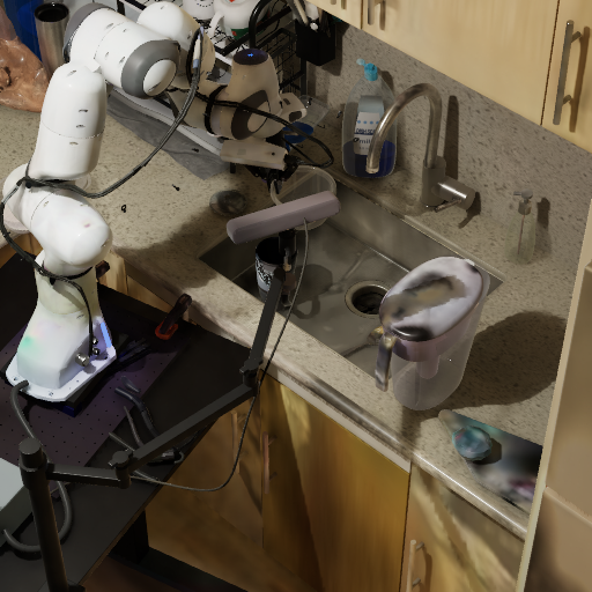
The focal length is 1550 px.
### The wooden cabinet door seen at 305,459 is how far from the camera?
Around 3.24 m.

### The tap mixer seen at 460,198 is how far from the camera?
Around 3.27 m.

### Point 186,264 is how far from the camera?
Around 3.23 m.

